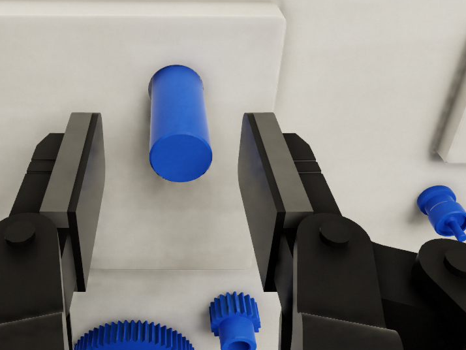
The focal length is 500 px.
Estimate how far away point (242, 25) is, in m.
0.14
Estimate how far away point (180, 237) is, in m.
0.19
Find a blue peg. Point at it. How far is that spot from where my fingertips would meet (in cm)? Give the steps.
Where the fingertips would meet: at (172, 156), depth ≈ 12.2 cm
Blue peg: at (175, 97), depth ≈ 13.4 cm
Forward = object depth - fingertip depth = 13.4 - 12.2 = 1.2 cm
Right of the fingertips ≈ 0.1 cm
Down from the fingertips ≈ -1.5 cm
Straight-line distance = √(forward² + right² + down²) = √(1.2² + 0.1² + (-1.5)²) = 1.9 cm
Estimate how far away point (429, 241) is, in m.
0.08
